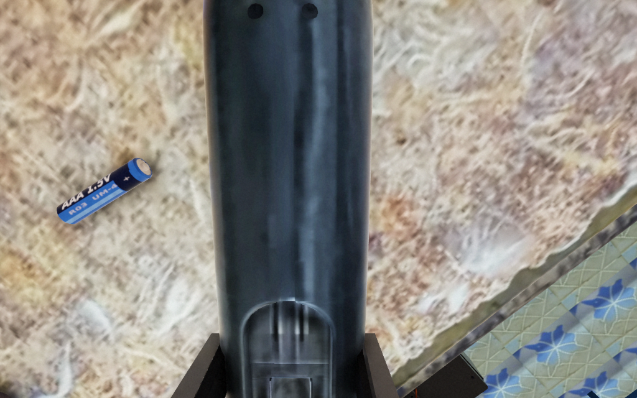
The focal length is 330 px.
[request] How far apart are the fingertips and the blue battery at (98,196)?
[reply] 4.1 in.
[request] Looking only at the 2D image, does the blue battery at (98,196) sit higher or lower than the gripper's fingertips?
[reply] Higher.
